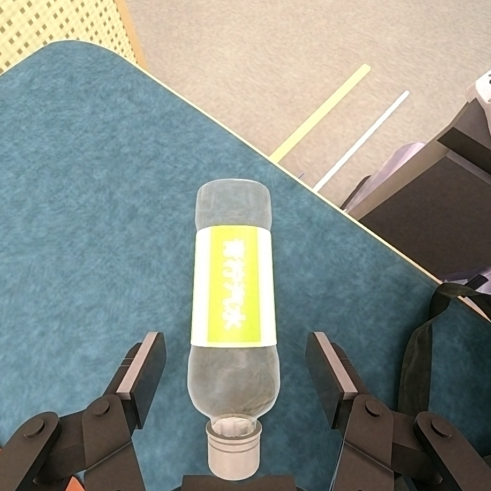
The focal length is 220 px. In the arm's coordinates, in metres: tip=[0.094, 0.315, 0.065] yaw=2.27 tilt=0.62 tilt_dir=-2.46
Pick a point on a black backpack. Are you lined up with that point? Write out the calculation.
Black backpack: pixel (410, 390)
Spot straight below the gripper: (234, 333)
Offset right in the picture: about 0.130 m
Offset up in the picture: about -0.040 m
Picture right, in the arm's axes = (cos(yaw), sin(yaw)) = (cos(2.27), sin(2.27)) = (-0.644, 0.765)
Picture up, in the arm's axes = (-sin(yaw), cos(yaw)) = (-0.765, -0.644)
Move = offset right * picture right + offset up * picture up = 0.130 * (-0.644, 0.765) + (-0.040) * (-0.765, -0.644) = (-0.053, 0.125) m
Goal = tip + move = (0.094, 0.315) + (-0.053, 0.125) = (0.041, 0.440) m
Distance to move = sqrt((-0.053)^2 + 0.125^2) = 0.136 m
Lined up (within 0.02 m)? 0.136 >= 0.02, so no
